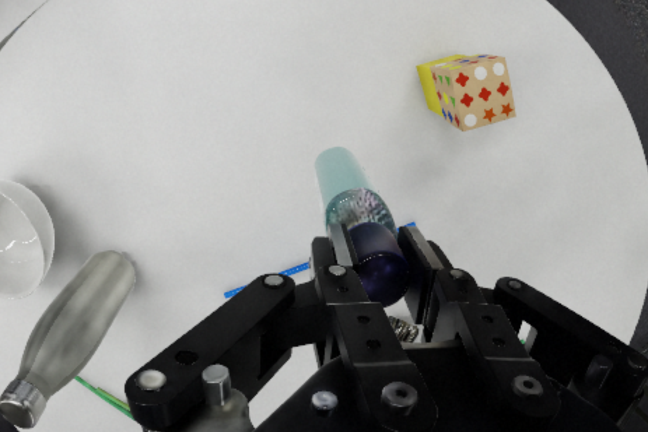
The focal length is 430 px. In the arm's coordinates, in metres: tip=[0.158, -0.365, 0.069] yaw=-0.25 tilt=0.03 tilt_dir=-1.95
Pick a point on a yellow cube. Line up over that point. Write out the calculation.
Yellow cube: pixel (426, 84)
Spot straight below the gripper: (364, 237)
Offset right in the picture ≈ 0.104 m
Offset up in the picture ≈ 0.046 m
Picture right, in the arm's axes = (cos(yaw), sin(yaw)) = (cos(-0.25), sin(-0.25)) = (0.969, -0.247)
Picture up, in the arm's axes = (-sin(yaw), cos(yaw)) = (0.247, 0.969)
Move = offset right × picture right + offset up × picture up = 0.104 × (0.969, -0.247) + 0.046 × (0.247, 0.969) = (0.112, 0.019) m
Target = tip + move = (0.158, -0.365) + (0.112, 0.019) = (0.270, -0.346) m
Distance to move = √(0.112² + 0.019²) = 0.114 m
Lined up to begin with (within 0.02 m)? 0.114 ≥ 0.02, so no
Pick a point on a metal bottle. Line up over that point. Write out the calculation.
Metal bottle: pixel (63, 353)
Spot straight below the gripper: (364, 237)
Offset right in the picture ≈ -0.231 m
Offset up in the picture ≈ -0.175 m
Picture right, in the arm's axes = (cos(yaw), sin(yaw)) = (cos(-0.25), sin(-0.25)) = (0.969, -0.247)
Picture up, in the arm's axes = (-sin(yaw), cos(yaw)) = (0.247, 0.969)
Move = offset right × picture right + offset up × picture up = -0.231 × (0.969, -0.247) + (-0.175) × (0.247, 0.969) = (-0.267, -0.113) m
Target = tip + move = (0.158, -0.365) + (-0.267, -0.113) = (-0.109, -0.478) m
Distance to move = √((-0.267)² + (-0.113)²) = 0.290 m
Lined up to begin with (within 0.02 m)? 0.290 ≥ 0.02, so no
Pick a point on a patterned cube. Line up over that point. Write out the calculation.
Patterned cube: pixel (468, 102)
Spot straight below the gripper: (364, 237)
Offset right in the picture ≈ 0.115 m
Offset up in the picture ≈ 0.041 m
Picture right, in the arm's axes = (cos(yaw), sin(yaw)) = (cos(-0.25), sin(-0.25)) = (0.969, -0.247)
Picture up, in the arm's axes = (-sin(yaw), cos(yaw)) = (0.247, 0.969)
Move = offset right × picture right + offset up × picture up = 0.115 × (0.969, -0.247) + 0.041 × (0.247, 0.969) = (0.122, 0.011) m
Target = tip + move = (0.158, -0.365) + (0.122, 0.011) = (0.280, -0.354) m
Distance to move = √(0.122² + 0.011²) = 0.122 m
Lined up to begin with (within 0.02 m)? 0.122 ≥ 0.02, so no
